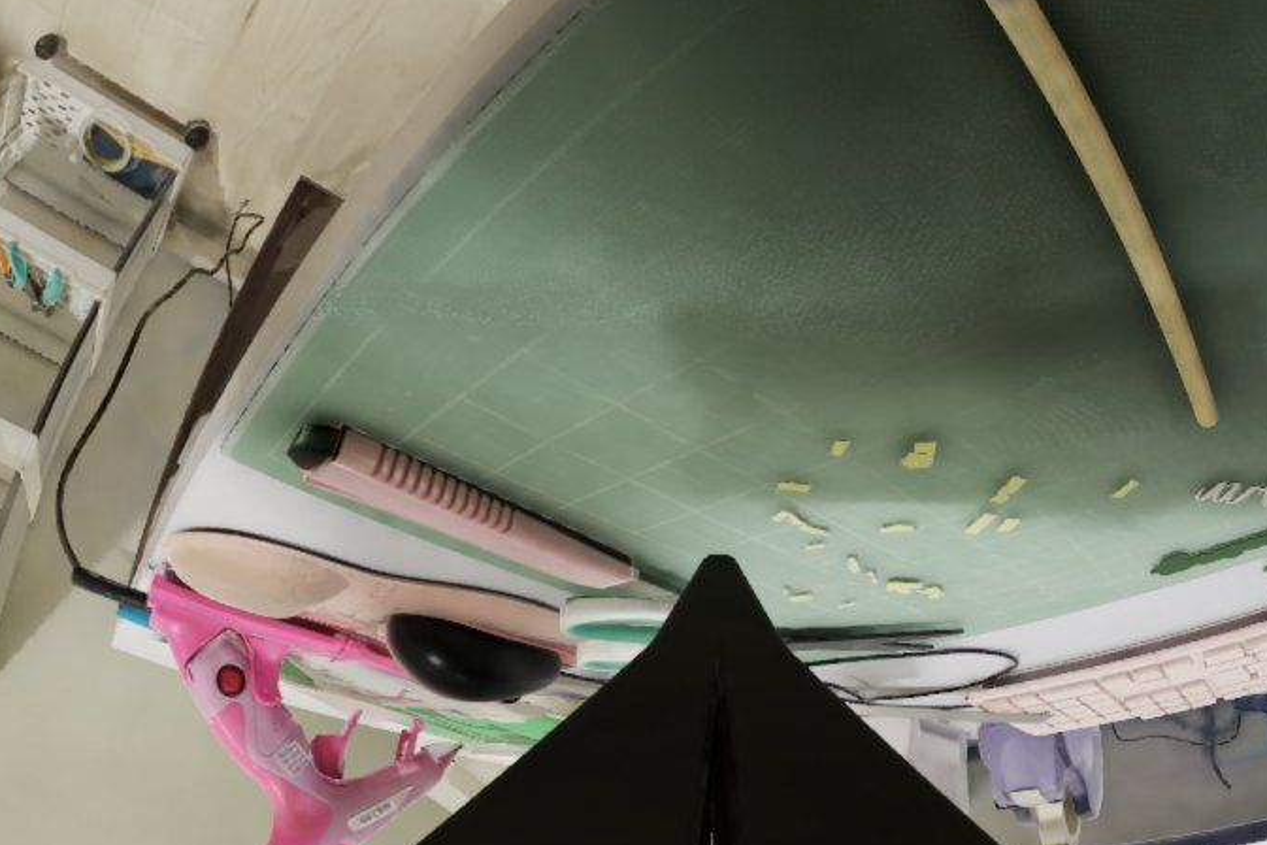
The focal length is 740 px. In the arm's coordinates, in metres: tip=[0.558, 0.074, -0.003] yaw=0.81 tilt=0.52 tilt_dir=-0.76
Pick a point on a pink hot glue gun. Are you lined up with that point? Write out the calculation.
Pink hot glue gun: pixel (308, 770)
Spot straight below the gripper: (726, 345)
Error right in the picture ≈ -0.214 m
Error up in the picture ≈ -0.264 m
Picture right, in the arm's axes = (cos(yaw), sin(yaw)) = (cos(0.81), sin(0.81)) = (0.689, 0.724)
Picture up, in the arm's axes = (-sin(yaw), cos(yaw)) = (-0.724, 0.689)
Move = error right × picture right + error up × picture up = -0.214 × (0.689, 0.724) + (-0.264) × (-0.724, 0.689) = (0.044, -0.337) m
New position = tip + move = (0.558, 0.074) + (0.044, -0.337) = (0.602, -0.263) m
Length of the move = √(0.044² + (-0.337)²) = 0.340 m
Lined up (within 0.02 m)? 0.340 ≥ 0.02, so no
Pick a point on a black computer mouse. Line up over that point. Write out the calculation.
Black computer mouse: pixel (449, 661)
Spot straight below the gripper: (726, 345)
Error right in the picture ≈ -0.121 m
Error up in the picture ≈ -0.213 m
Picture right, in the arm's axes = (cos(yaw), sin(yaw)) = (cos(0.81), sin(0.81)) = (0.689, 0.724)
Picture up, in the arm's axes = (-sin(yaw), cos(yaw)) = (-0.724, 0.689)
Move = error right × picture right + error up × picture up = -0.121 × (0.689, 0.724) + (-0.213) × (-0.724, 0.689) = (0.071, -0.234) m
New position = tip + move = (0.558, 0.074) + (0.071, -0.234) = (0.629, -0.160) m
Length of the move = √(0.071² + (-0.234)²) = 0.245 m
Lined up before the move (within 0.02 m)? 0.245 ≥ 0.02, so no
